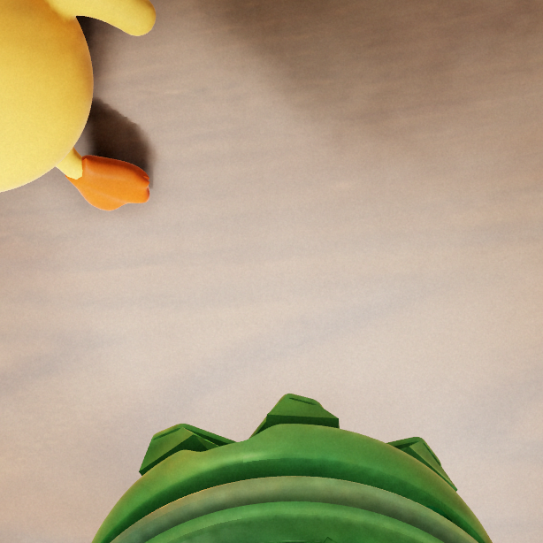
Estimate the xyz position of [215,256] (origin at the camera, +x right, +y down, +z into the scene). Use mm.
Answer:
(-14, -4, 188)

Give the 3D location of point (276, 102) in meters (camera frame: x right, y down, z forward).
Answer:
(0.001, -0.039, 0.172)

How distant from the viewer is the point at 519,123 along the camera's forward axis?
17.2 centimetres

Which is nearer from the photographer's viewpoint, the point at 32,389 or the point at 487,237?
the point at 487,237

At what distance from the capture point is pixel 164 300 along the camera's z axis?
0.194m

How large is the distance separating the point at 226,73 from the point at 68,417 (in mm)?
106

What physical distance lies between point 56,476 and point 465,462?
118mm

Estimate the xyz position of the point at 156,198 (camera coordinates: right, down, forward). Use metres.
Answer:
(-0.028, -0.018, 0.183)

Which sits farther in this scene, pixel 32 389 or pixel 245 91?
pixel 32 389

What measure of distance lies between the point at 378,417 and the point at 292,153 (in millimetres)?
77

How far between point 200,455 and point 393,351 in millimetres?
125

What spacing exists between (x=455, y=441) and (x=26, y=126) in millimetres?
140

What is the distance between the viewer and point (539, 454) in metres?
0.207

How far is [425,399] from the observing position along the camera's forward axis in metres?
0.202

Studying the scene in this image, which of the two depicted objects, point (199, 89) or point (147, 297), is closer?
point (199, 89)

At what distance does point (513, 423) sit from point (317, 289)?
0.066 metres

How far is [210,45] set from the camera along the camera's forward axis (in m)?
0.168

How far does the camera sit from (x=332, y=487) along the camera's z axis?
0.225 feet

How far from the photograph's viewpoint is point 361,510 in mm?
68

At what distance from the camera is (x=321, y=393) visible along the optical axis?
203mm

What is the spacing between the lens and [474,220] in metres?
0.181
